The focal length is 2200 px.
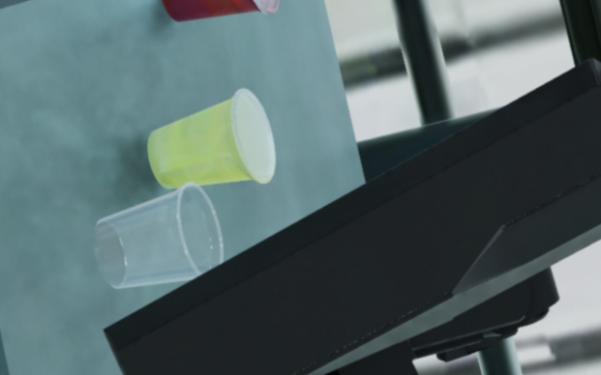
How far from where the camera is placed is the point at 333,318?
1.234 metres

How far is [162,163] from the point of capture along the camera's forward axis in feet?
5.516

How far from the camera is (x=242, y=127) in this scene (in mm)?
1714

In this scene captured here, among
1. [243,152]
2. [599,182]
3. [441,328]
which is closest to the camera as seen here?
[599,182]

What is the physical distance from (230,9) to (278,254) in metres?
0.552

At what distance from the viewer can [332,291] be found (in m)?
1.235

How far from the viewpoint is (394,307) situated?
1.222 metres

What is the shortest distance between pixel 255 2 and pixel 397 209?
1.836 feet

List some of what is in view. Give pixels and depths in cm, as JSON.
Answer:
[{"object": "clear plastic cup", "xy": [182, 242], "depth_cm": 152.5}, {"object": "yellow cup", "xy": [189, 152], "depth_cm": 167.0}]

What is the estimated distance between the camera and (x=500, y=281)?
48.74 inches

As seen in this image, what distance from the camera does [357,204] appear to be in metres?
1.244

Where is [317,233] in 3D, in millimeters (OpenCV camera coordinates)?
(10, 26, 1246)

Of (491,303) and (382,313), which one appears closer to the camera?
(382,313)

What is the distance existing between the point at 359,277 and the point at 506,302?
0.870ft

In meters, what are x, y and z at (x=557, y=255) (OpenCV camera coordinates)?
(0.145, 0.038, 1.241)

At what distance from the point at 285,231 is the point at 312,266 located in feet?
0.118

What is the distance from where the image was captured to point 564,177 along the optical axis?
119.4 centimetres

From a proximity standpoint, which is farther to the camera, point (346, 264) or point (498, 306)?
point (498, 306)
